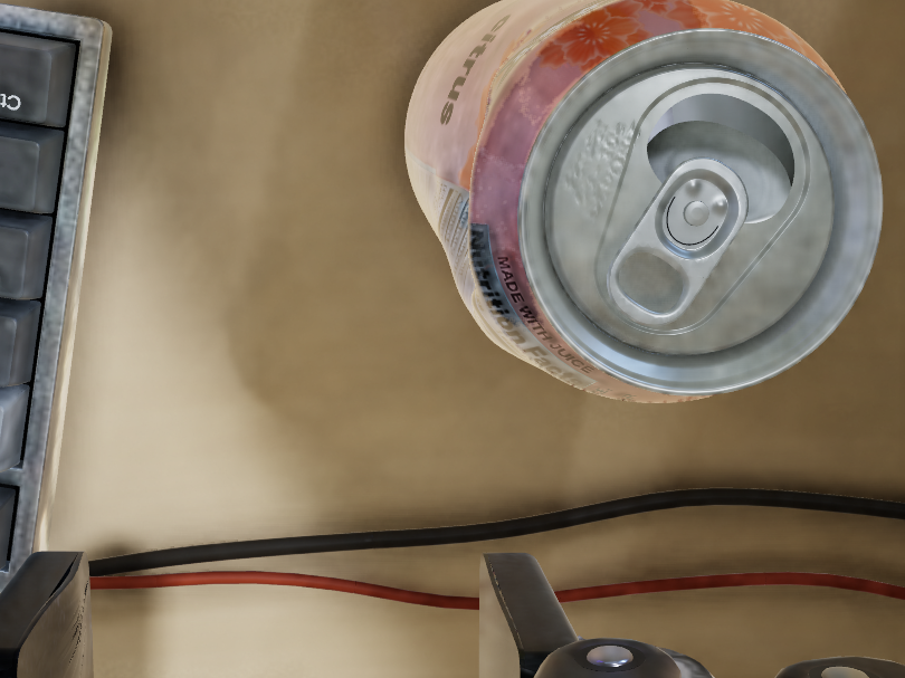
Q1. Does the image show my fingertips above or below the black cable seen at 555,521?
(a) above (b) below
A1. (b)

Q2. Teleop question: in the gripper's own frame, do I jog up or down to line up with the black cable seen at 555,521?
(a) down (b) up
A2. (a)

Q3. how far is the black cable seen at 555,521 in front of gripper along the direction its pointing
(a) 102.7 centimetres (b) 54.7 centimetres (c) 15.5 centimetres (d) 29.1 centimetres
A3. (c)

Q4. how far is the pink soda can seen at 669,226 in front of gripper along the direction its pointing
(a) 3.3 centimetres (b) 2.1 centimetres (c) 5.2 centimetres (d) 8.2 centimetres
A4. (a)

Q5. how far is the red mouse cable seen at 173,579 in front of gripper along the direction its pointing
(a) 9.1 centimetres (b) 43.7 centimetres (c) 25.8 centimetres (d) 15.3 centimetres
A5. (d)

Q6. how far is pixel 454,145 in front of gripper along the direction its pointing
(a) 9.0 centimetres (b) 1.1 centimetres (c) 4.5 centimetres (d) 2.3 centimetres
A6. (a)

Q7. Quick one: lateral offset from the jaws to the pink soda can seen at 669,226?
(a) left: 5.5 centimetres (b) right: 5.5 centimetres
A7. (b)

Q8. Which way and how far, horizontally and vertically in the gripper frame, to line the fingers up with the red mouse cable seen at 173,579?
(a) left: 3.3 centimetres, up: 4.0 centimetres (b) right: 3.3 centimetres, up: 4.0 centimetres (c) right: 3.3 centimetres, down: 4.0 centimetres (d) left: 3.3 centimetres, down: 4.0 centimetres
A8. (d)

